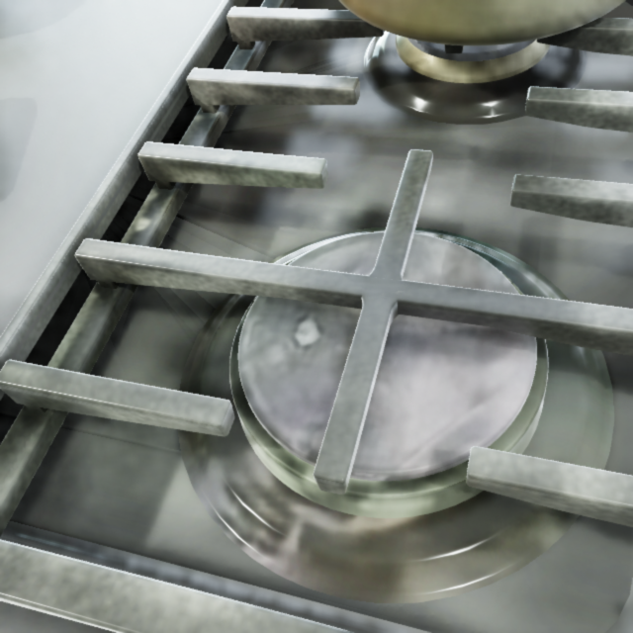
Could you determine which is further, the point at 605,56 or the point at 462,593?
the point at 605,56

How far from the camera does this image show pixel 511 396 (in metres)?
0.245

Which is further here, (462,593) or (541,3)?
(541,3)

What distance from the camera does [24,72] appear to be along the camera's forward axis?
373 mm

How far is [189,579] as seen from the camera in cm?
25.0

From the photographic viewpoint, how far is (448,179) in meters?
0.362

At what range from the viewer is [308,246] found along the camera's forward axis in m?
0.344

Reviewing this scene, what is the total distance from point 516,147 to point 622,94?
0.084 metres

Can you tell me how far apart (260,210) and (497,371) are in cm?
16.7

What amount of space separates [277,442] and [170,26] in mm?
254

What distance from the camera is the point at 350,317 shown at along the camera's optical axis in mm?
274

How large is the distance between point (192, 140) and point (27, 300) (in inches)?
4.80

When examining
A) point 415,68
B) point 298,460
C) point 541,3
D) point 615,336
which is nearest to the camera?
point 615,336

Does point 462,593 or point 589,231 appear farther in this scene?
point 589,231

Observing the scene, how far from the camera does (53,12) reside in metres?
0.410

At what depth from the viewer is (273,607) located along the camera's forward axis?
0.239 metres

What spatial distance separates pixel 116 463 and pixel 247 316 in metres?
0.081

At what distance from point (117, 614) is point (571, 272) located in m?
0.236

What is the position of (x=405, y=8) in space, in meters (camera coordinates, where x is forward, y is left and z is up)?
(0.308, -0.039, 0.137)

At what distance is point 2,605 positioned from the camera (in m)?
0.217

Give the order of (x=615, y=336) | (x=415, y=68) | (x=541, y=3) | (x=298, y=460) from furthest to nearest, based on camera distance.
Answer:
1. (x=415, y=68)
2. (x=541, y=3)
3. (x=298, y=460)
4. (x=615, y=336)

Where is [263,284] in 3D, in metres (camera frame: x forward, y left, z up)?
(0.251, 0.019, 0.012)

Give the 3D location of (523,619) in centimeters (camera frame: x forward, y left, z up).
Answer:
(23.0, -6.9, -10.1)
